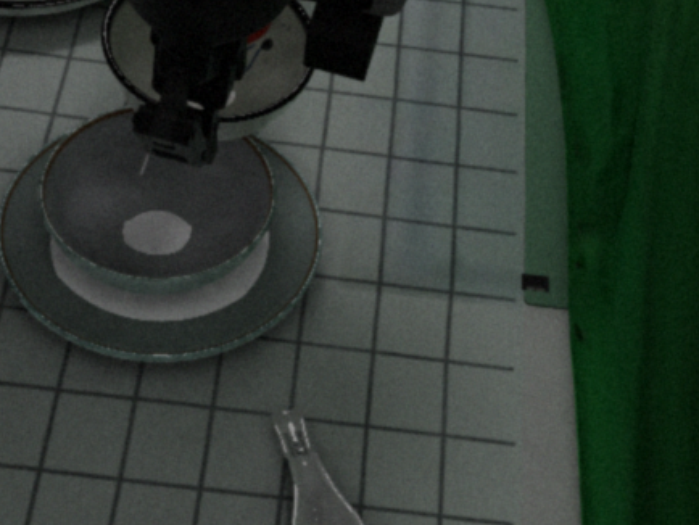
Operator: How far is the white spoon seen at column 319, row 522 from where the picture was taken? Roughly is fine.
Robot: Roughly 85 cm.
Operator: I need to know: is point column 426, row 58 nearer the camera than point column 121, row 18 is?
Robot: No
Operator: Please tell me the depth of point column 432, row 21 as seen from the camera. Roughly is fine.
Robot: Maybe 109 cm.
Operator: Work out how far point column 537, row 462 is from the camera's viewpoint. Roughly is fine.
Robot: I'd estimate 89 cm.
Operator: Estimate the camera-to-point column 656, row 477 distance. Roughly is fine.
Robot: 83 cm, roughly.
